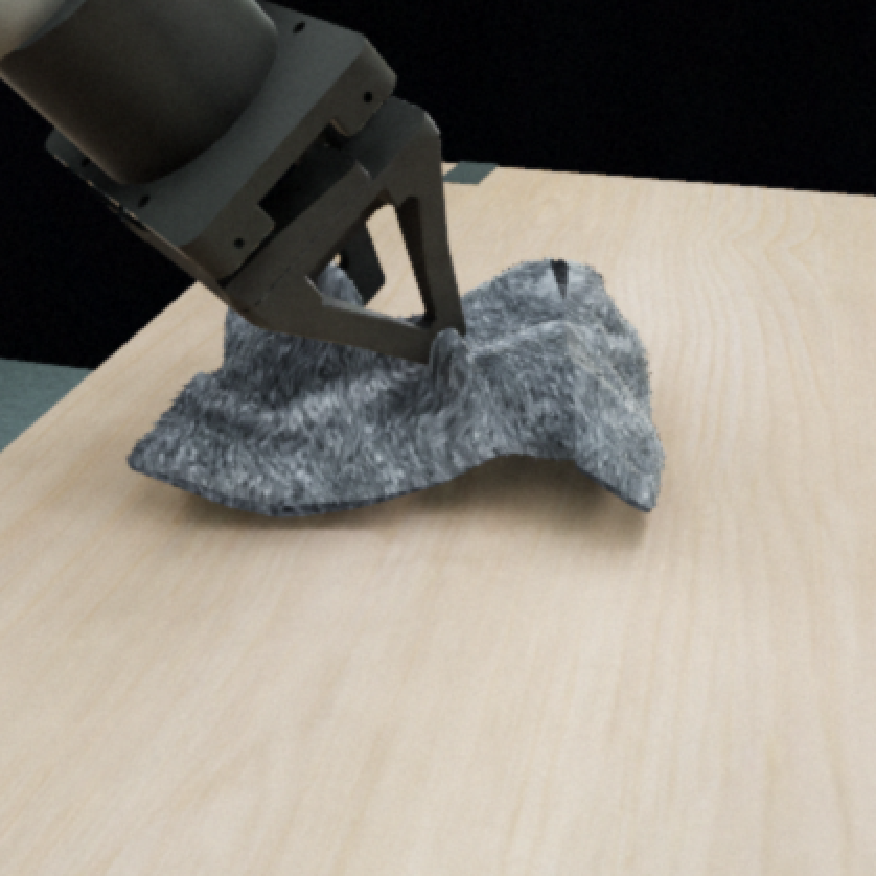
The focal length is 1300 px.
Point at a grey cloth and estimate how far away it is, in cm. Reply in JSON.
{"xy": [279, 448], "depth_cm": 37.1}
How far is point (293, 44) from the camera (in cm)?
31.4
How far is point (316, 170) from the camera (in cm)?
32.0
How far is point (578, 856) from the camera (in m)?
0.260
